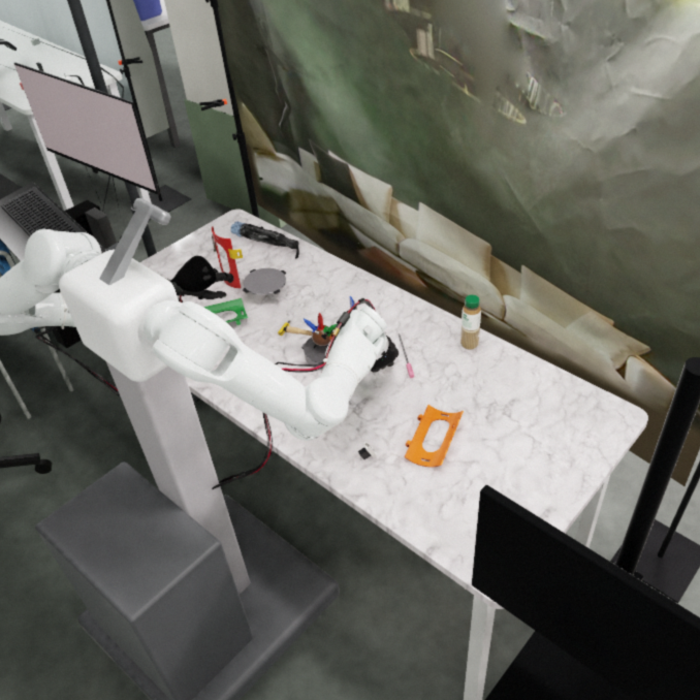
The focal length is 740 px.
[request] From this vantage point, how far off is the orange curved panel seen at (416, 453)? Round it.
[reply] 1.8 metres.
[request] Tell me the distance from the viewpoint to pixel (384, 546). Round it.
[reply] 2.5 metres.
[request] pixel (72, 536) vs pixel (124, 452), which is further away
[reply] Pixel (124, 452).
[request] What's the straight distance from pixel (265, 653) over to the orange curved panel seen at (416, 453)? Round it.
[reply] 0.8 metres.
